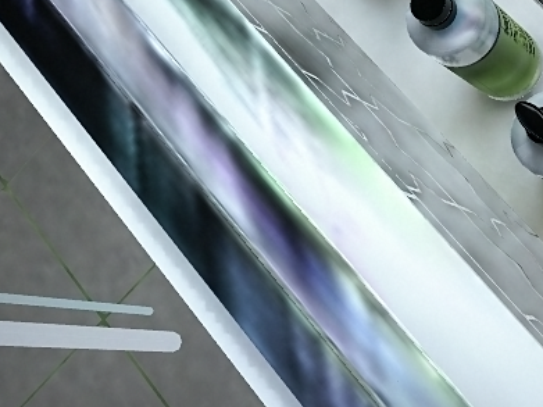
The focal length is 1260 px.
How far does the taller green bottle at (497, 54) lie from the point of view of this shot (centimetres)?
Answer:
95.1
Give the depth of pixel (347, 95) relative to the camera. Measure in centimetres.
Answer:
86.5
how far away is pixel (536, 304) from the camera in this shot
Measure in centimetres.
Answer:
77.6
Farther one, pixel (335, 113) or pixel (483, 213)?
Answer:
pixel (483, 213)
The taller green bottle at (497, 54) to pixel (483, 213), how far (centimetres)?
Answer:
12.8
